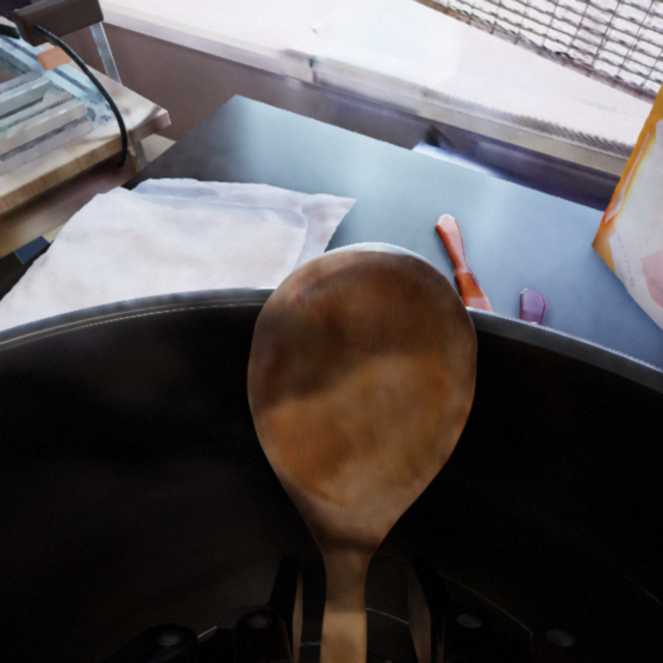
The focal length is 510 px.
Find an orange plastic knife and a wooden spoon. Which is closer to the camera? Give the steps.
Orange plastic knife: pixel (470, 296), depth ≈ 46.2 cm
Wooden spoon: pixel (375, 418), depth ≈ 11.9 cm
Depths: 11.9 < 46.2
Closer: wooden spoon
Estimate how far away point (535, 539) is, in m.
0.142
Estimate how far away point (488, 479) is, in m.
0.136
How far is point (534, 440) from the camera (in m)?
0.120
